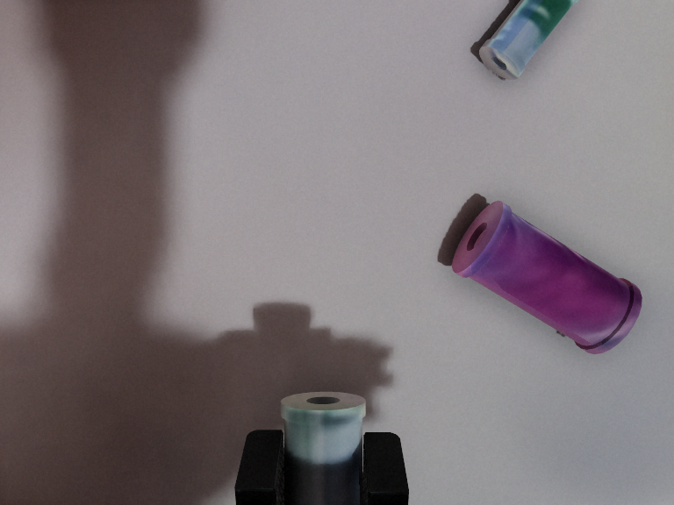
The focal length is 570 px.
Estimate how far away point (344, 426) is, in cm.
12.1
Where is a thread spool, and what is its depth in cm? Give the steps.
Position in the image: (334, 444)
Opposite edges: (284, 448), (362, 448)
Size in pixels = 362 − 284 = 78 px
True size ≈ 1.7 cm
Distance from the camera = focal length × true size ÷ size in pixels = 570 × 1.7 ÷ 78 = 12.4 cm
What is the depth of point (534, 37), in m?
0.17
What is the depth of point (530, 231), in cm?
17.0
